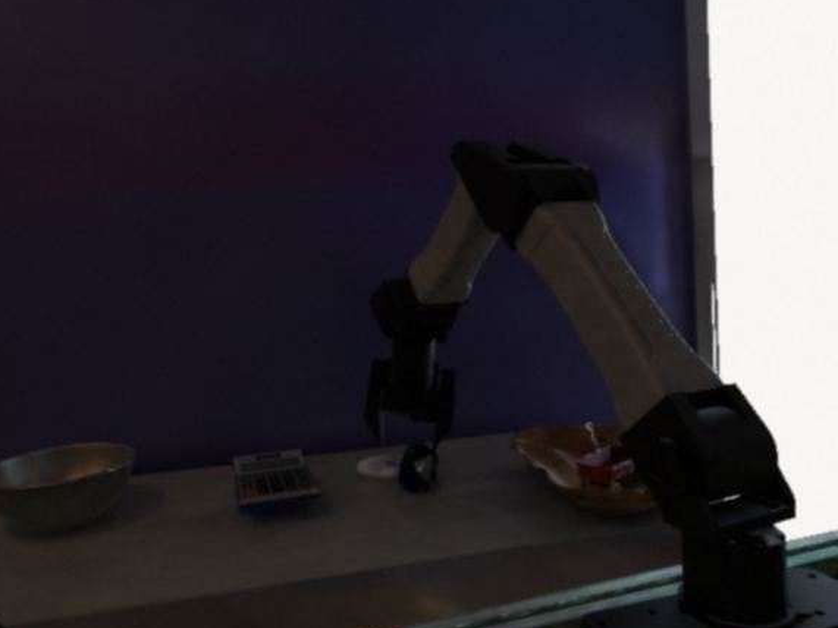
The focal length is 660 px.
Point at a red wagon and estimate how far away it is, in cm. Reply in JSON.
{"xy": [600, 465], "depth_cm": 85.9}
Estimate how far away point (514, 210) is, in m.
0.573
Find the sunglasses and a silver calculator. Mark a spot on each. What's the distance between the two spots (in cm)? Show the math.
Sunglasses: pixel (404, 477), depth: about 92.5 cm
Silver calculator: pixel (264, 470), depth: about 91.1 cm
Offset across the image: about 19.4 cm
Depth offset = 92.5 - 91.1 = 1.4 cm
Distance = sqrt(offset across the image^2 + depth offset^2) = sqrt(19.4^2 + 1.4^2) = 19.5 cm
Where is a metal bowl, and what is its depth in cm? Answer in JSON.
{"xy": [63, 501], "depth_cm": 80.8}
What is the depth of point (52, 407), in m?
1.050
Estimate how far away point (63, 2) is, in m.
1.035
